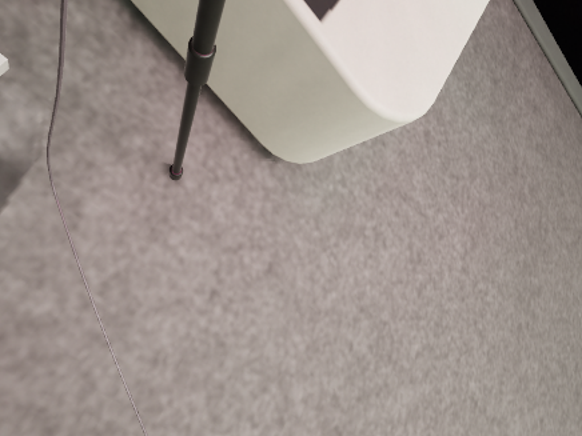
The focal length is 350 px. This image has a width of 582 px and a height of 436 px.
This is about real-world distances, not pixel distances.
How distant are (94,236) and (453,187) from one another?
1088 millimetres

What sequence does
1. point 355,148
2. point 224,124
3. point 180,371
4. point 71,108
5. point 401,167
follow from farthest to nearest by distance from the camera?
point 401,167 → point 355,148 → point 224,124 → point 180,371 → point 71,108

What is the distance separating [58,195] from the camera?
0.522 metres

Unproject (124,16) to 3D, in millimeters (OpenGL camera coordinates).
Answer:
(-317, 379, -637)

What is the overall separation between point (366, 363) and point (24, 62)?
3.123 feet

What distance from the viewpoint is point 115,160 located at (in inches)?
23.16

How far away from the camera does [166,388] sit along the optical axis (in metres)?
0.588

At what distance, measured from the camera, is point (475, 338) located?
3.966 ft

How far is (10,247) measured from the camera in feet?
1.539

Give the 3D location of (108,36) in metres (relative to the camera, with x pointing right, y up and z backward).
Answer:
(-0.337, 0.332, -0.612)

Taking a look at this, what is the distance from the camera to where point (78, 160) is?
0.549 m

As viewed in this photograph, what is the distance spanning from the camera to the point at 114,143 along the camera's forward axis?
1.939 ft

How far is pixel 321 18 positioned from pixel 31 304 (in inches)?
23.59

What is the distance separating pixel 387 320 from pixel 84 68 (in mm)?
899

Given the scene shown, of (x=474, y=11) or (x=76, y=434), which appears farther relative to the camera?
(x=474, y=11)

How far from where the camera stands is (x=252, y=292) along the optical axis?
729 millimetres

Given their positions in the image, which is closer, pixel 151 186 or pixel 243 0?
pixel 243 0

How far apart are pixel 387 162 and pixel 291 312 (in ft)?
1.717

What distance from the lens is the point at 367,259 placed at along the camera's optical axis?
0.956 metres

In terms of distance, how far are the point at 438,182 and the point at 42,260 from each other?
3.606 ft

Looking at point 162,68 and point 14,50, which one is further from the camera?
point 162,68

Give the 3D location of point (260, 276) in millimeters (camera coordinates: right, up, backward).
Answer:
(-71, -127, -746)

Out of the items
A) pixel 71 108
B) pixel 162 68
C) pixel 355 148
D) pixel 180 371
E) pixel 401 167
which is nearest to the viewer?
pixel 71 108
